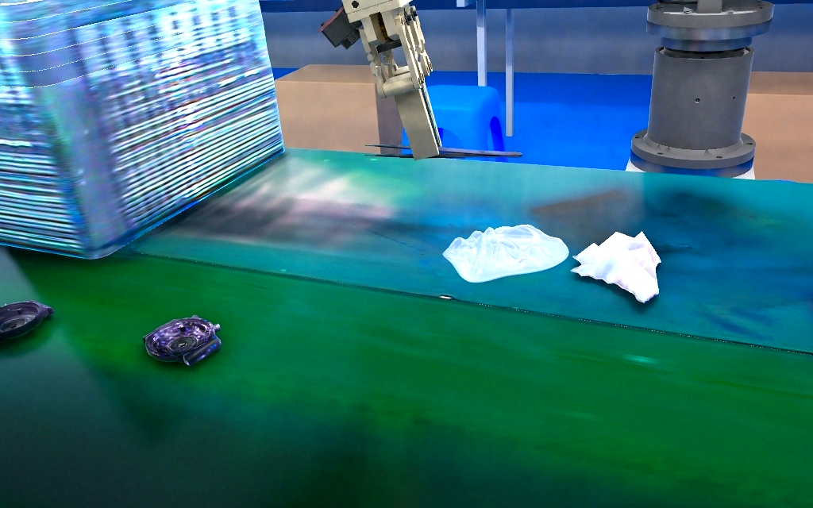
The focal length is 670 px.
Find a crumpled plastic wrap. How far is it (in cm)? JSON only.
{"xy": [508, 253], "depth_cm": 49.8}
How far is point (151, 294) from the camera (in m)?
0.520
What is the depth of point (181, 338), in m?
0.457
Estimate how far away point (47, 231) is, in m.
0.587
